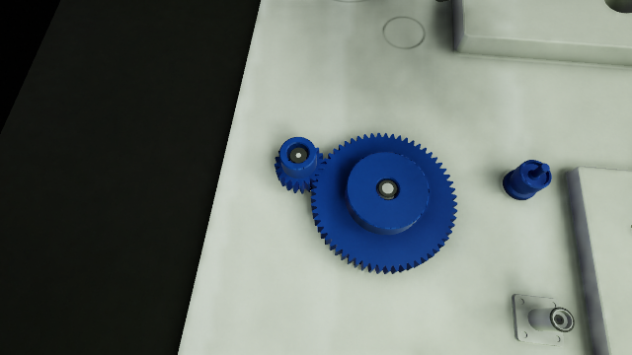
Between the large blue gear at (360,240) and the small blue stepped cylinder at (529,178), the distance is 7.6 cm.
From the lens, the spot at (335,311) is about 14.5 cm away.
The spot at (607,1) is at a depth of 19.6 cm.
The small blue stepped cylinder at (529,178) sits 15.1 cm from the camera.
